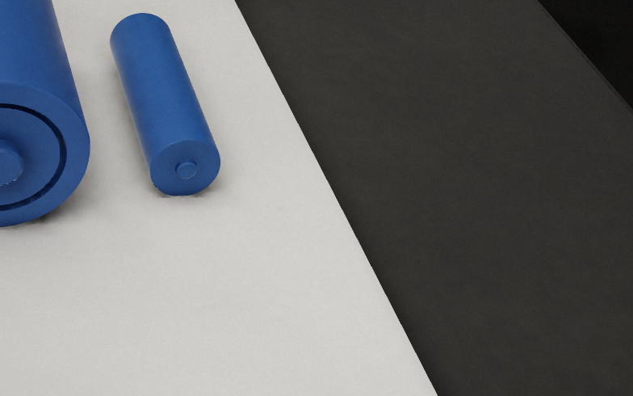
Query: Distance, the spot at [22, 161] to the thin blue cylinder at [170, 104]?
Result: 3.9 centimetres
Query: What is the distance between the spot at [320, 136] and the spot at [559, 121], measured point to point?
Result: 7.3 centimetres
Query: camera distance: the spot at [22, 161] less than the thin blue cylinder at [170, 104]?
Result: yes
Query: What's the z-distance of the spot at [559, 121] from the camera?
Result: 27.3 centimetres
